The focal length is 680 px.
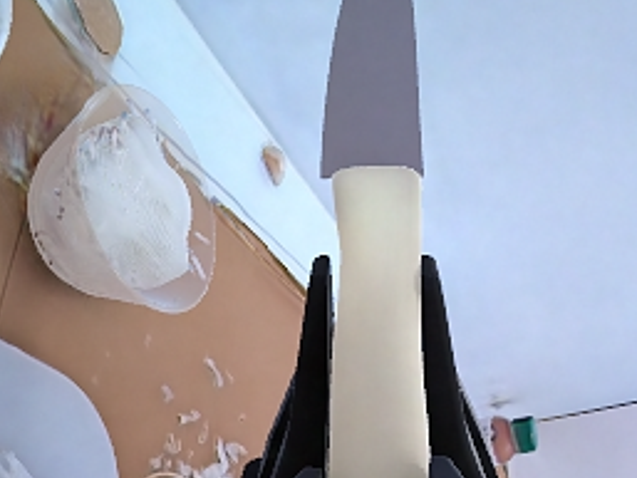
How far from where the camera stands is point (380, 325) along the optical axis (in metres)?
0.121

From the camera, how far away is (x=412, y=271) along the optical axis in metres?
0.130

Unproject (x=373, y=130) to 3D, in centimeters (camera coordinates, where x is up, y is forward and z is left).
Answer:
(2.5, 15.2, -1.2)

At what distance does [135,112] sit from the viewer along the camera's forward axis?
34.0cm

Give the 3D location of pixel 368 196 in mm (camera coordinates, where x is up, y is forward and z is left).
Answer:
(9, 137, -10)

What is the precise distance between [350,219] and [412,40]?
5.8 centimetres

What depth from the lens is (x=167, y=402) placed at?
1.273 ft

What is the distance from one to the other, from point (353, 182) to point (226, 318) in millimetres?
353

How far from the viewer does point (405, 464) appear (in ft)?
0.357

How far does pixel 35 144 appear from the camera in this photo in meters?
0.336

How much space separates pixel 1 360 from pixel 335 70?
0.675 ft

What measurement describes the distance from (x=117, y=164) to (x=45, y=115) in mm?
73

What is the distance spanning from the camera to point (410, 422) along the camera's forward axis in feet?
0.369

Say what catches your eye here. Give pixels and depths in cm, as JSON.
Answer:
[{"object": "knife", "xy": [370, 35], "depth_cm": 16.7}]

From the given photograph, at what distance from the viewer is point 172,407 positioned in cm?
39.1
